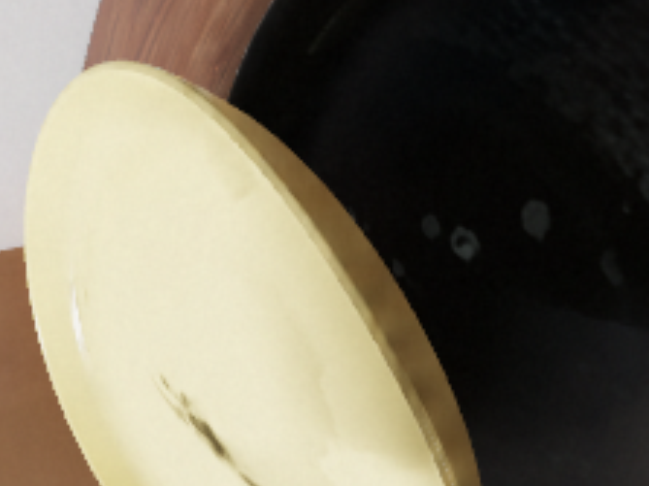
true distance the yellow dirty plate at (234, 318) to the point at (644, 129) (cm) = 10.7
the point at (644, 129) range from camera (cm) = 10.2
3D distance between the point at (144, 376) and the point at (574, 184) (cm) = 14.7
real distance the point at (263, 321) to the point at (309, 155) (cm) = 10.2
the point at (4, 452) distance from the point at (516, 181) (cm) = 72.5
